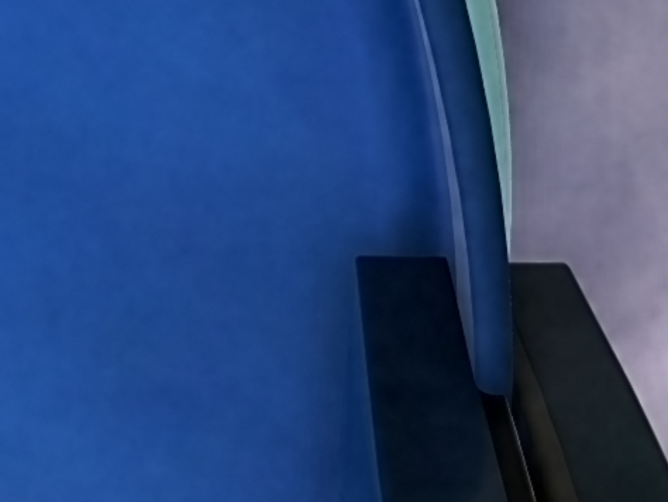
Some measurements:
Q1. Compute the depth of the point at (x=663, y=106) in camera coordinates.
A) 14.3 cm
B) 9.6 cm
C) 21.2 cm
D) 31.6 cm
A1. B)

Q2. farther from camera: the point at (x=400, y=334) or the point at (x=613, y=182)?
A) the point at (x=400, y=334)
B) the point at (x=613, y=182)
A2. B)

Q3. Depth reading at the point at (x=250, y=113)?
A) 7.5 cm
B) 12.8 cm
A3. A)

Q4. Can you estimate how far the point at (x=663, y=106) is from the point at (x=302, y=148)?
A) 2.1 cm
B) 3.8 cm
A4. B)

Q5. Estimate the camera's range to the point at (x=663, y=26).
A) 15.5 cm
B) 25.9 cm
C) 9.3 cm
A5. C)

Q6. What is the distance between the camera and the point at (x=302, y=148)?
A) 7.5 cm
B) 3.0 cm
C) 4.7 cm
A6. A)

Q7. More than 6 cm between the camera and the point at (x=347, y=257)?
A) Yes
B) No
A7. A)

